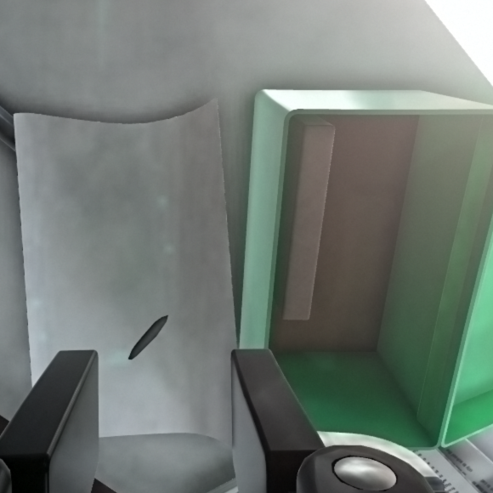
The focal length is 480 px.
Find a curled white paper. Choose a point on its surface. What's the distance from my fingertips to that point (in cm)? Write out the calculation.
Where the fingertips would meet: pixel (167, 402), depth ≈ 8.9 cm
Curled white paper: pixel (132, 198), depth ≈ 21.5 cm
Ahead = object depth - fingertip depth = 21.5 - 8.9 = 12.6 cm
Right of the fingertips ≈ -1.9 cm
Down from the fingertips ≈ -3.9 cm
Straight-line distance = √(ahead² + right² + down²) = √(12.6² + (-1.9)² + (-3.9)²) = 13.3 cm
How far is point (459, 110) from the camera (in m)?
0.153
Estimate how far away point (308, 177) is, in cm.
16.8
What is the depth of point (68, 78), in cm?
20.8
